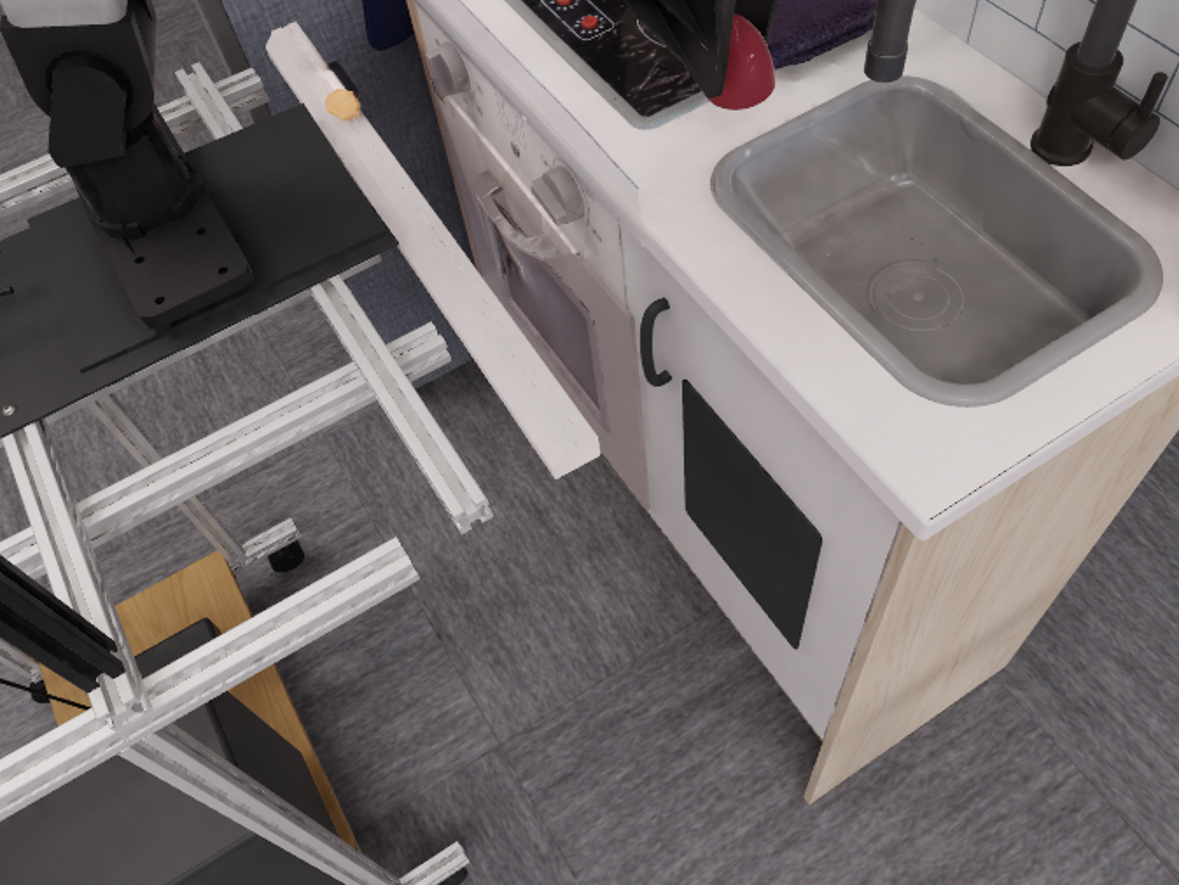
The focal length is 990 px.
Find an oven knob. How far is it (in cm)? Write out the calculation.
Pixel: (567, 195)
Edges: (543, 173), (577, 220)
Size in pixels = √((577 − 543)² + (220 − 173)²) = 58 px
Physical size ≈ 4.1 cm
Distance from the camera = focal length × physical size ÷ size in pixels = 990 × 4.1 ÷ 58 = 70.0 cm
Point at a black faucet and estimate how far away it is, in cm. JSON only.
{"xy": [1130, 128], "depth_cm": 56.7}
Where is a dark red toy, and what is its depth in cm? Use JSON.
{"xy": [760, 70], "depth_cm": 57.0}
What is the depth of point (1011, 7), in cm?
64.4
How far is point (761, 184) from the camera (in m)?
0.662
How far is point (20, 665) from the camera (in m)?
1.096
